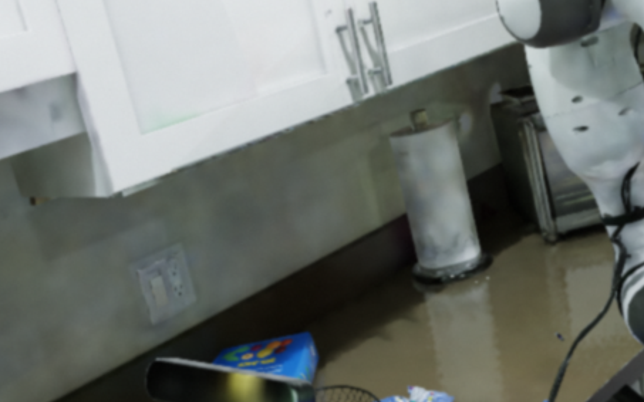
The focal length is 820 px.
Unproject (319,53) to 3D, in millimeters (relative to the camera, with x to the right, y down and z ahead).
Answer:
(-6, -218, 1238)

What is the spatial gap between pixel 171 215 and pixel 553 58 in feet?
2.416

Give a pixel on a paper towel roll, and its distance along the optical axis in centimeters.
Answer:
(445, 199), 166.9 centimeters

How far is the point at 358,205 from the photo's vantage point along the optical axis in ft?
5.792

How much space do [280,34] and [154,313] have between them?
20.97 inches

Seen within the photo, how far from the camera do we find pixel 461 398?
48.50 inches

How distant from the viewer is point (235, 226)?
1531 mm

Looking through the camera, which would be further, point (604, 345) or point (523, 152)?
point (523, 152)

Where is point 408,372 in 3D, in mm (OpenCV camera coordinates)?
(140, 280, 1348)

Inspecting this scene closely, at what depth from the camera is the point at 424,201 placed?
1.675m

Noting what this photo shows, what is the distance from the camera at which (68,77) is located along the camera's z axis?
0.990 meters

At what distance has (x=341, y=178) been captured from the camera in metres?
1.729

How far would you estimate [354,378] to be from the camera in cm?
136.9

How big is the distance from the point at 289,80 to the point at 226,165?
359 millimetres

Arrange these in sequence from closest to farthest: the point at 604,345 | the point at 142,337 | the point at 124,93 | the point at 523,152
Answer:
the point at 124,93, the point at 604,345, the point at 142,337, the point at 523,152

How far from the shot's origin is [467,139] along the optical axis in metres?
2.025

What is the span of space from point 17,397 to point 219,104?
0.561 m
